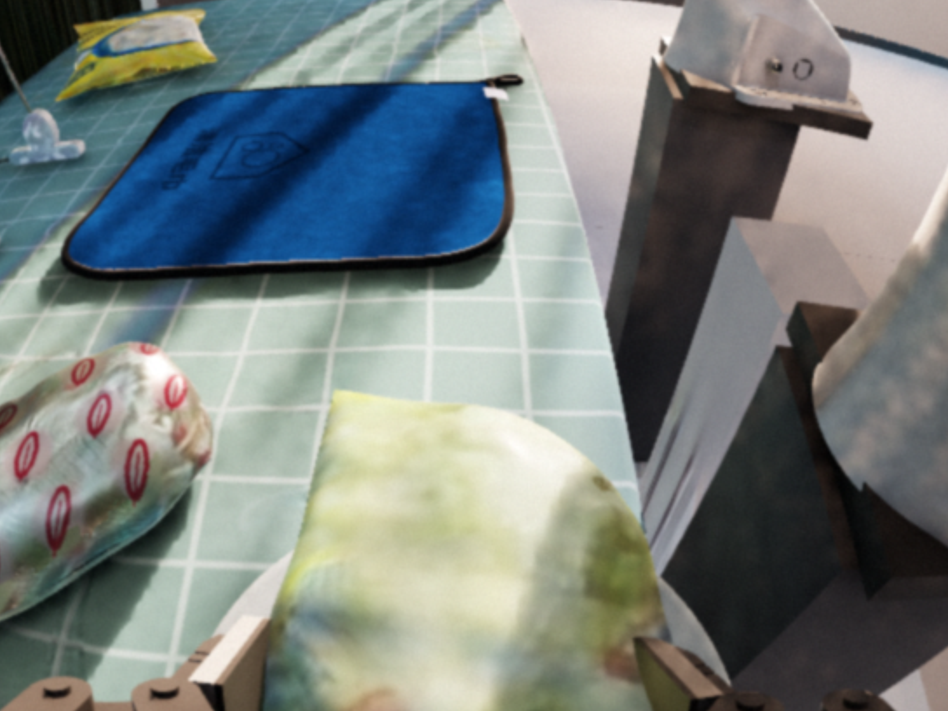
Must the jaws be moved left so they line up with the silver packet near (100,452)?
yes
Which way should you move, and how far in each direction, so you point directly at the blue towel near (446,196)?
left: 0 inches, up: 7 inches
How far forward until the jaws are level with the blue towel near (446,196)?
approximately 11 inches
